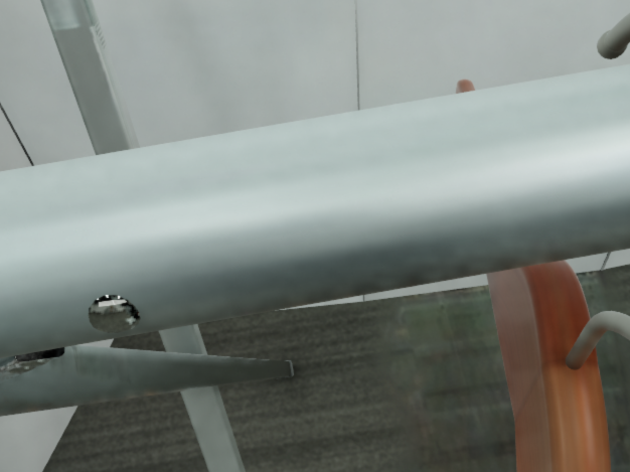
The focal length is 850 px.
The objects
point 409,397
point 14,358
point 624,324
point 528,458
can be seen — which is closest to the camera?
point 624,324

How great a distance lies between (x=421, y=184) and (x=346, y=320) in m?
1.378

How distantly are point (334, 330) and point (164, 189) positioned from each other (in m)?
1.372

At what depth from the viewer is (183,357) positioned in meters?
0.551

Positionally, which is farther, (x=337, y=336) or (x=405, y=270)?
(x=337, y=336)

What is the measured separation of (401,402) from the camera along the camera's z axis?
4.565 ft

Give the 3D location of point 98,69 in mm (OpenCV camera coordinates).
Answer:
(-136, -104, 529)

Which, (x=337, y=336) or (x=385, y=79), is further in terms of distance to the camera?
(x=337, y=336)

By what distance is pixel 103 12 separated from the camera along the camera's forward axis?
91.7 cm

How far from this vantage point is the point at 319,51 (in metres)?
1.006

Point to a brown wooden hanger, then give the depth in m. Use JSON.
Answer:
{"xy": [567, 432], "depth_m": 0.178}

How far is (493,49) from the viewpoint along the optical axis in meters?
1.024

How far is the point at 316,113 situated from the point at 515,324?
2.929 feet

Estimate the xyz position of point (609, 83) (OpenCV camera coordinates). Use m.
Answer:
(0.039, -0.020, 0.114)

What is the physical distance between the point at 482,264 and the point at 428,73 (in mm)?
965

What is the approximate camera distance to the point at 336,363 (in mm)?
1435

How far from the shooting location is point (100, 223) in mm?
107

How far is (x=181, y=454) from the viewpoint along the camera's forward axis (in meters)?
1.367
